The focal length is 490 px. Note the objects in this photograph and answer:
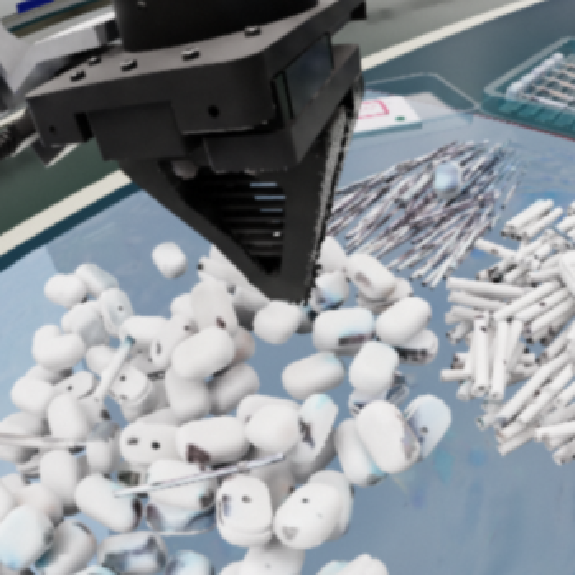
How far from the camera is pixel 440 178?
33.7 cm

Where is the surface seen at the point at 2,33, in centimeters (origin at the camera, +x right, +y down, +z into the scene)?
(-10.3, -8.0, 13.6)

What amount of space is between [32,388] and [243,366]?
0.12 metres

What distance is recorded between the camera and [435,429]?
206 mm

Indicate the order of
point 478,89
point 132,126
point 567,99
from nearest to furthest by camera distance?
point 132,126
point 567,99
point 478,89

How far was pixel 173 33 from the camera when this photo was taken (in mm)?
101

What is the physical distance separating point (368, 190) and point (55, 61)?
0.27 metres

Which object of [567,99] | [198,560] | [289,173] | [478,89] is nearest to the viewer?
[289,173]

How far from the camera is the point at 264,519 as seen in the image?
0.17 meters

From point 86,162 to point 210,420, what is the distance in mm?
433

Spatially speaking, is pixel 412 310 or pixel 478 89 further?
pixel 478 89

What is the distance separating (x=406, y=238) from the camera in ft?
1.05

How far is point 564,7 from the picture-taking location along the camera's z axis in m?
0.80

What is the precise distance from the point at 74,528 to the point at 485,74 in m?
0.61

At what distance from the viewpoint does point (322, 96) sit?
0.11 meters

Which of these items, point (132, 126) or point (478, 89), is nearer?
point (132, 126)

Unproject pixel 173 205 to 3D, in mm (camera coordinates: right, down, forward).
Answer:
(-36, -24, 150)

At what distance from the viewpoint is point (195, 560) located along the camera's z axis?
184 millimetres

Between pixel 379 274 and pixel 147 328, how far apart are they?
13.3cm

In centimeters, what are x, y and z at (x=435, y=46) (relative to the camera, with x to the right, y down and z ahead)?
(21.7, -35.9, 65.3)

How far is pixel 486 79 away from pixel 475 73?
0.03 metres

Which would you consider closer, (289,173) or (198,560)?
(289,173)

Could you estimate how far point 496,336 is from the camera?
0.21 meters
